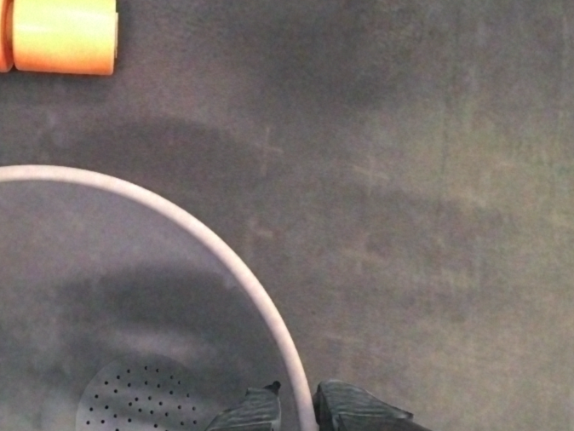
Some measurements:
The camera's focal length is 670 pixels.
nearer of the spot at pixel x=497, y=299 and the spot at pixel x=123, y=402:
spot at pixel x=123, y=402
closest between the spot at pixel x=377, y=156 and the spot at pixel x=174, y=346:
spot at pixel x=174, y=346
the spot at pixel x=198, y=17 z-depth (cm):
31.9
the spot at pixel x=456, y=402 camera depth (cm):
30.3
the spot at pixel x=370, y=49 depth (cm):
33.6
